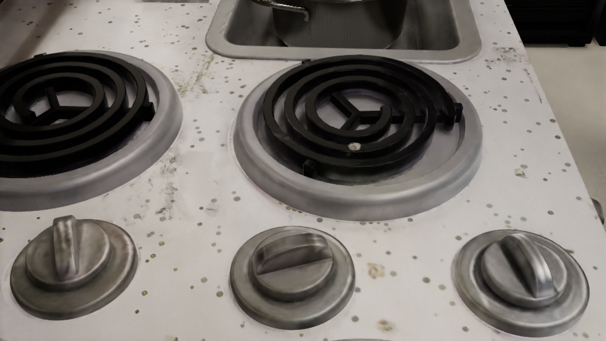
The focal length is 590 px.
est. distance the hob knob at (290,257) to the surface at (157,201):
8.5 cm
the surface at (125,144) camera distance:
31.5 cm
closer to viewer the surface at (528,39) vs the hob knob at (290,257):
the hob knob at (290,257)
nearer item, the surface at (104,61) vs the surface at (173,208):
the surface at (173,208)
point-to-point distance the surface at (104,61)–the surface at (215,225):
14.6 cm
